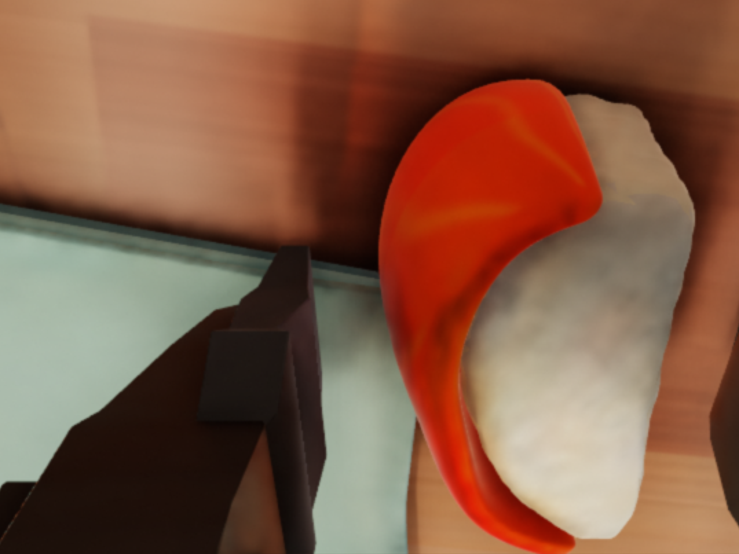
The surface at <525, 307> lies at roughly 7.6 centimetres from the camera.
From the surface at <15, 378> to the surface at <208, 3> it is 6.1 centimetres.
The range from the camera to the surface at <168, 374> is 7.5 centimetres.
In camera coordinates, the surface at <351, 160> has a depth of 9.6 centimetres.
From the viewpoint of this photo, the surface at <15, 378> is 11.4 centimetres away.
